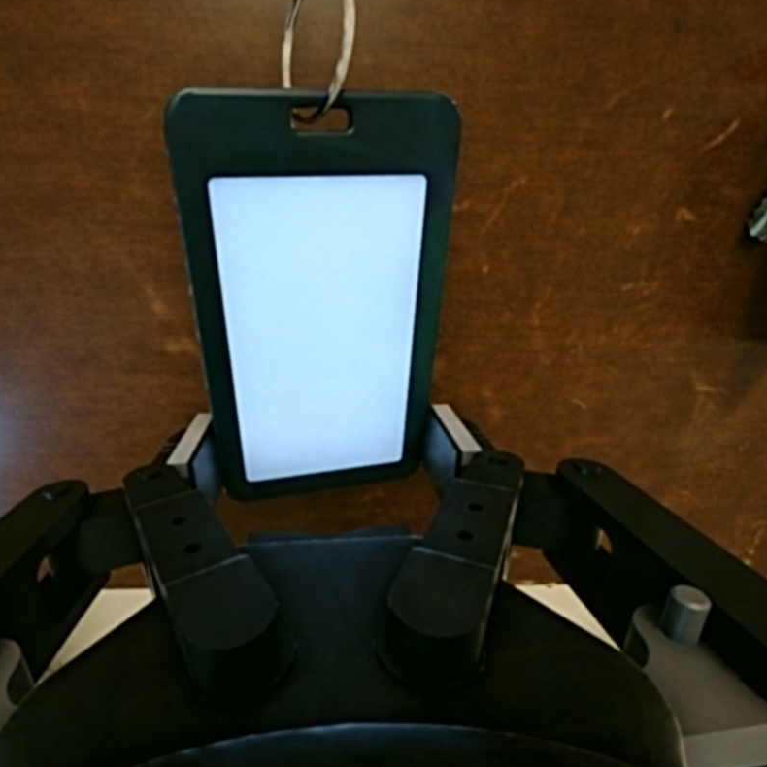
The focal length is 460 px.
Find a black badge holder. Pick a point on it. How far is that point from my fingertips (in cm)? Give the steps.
Where the fingertips would meet: pixel (324, 436), depth ~ 15.3 cm
Black badge holder: pixel (317, 325), depth ~ 12.6 cm
Ahead = object depth - fingertip depth = 12.6 - 15.3 = -2.7 cm
Right of the fingertips ~ -0.1 cm
Down from the fingertips ~ -3.1 cm
Distance = sqrt(ahead**2 + right**2 + down**2) = sqrt((-2.7)**2 + (-0.1)**2 + (-3.1)**2) = 4.1 cm
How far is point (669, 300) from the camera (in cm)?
18.1
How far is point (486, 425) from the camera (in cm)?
19.9
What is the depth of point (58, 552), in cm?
9.9
